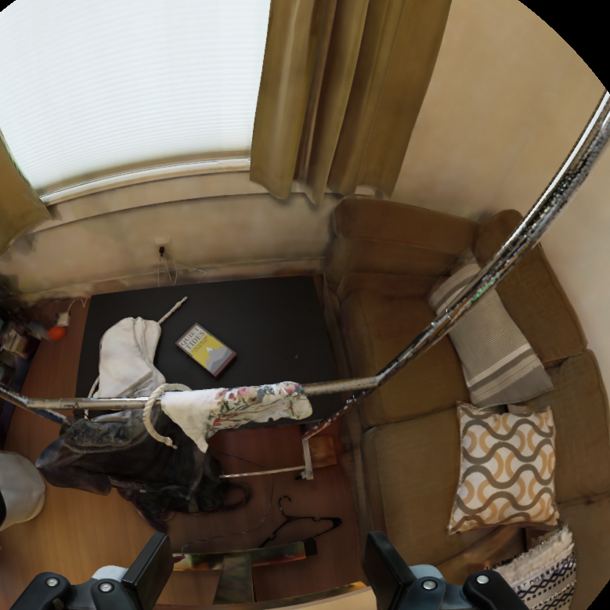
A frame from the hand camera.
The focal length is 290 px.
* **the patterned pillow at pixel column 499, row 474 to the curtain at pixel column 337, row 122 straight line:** 116.3 centimetres.
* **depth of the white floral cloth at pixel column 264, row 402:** 45.8 centimetres.
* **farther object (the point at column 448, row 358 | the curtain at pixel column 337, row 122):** The point at column 448, row 358.
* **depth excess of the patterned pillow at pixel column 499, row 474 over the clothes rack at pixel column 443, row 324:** 33.7 centimetres.
